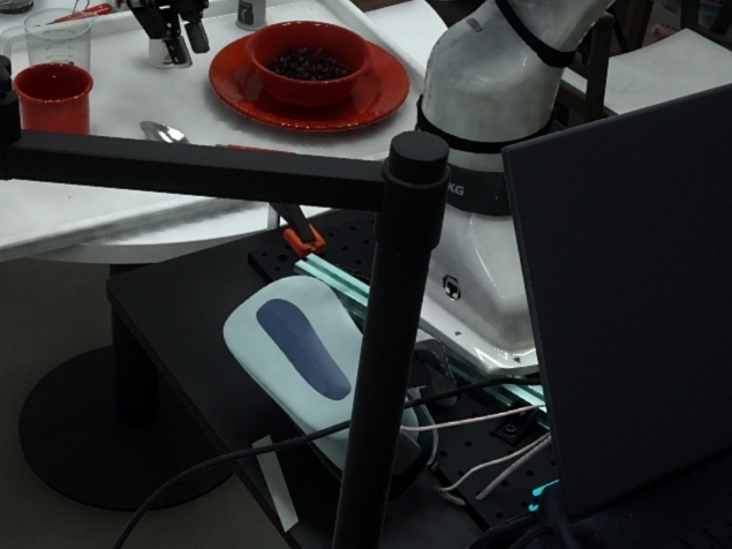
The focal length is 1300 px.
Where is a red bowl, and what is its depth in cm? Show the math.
Position in the image: (331, 91)
Endpoints: (251, 64), (372, 64)
Apparent size = 372 - 251 = 121 px
Actual size ~ 15.2 cm
Depth = focal length * actual size / apparent size = 1300 * 15.2 / 121 = 163.3 cm
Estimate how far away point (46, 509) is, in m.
2.064
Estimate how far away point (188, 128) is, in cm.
159.4
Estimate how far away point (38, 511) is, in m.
2.059
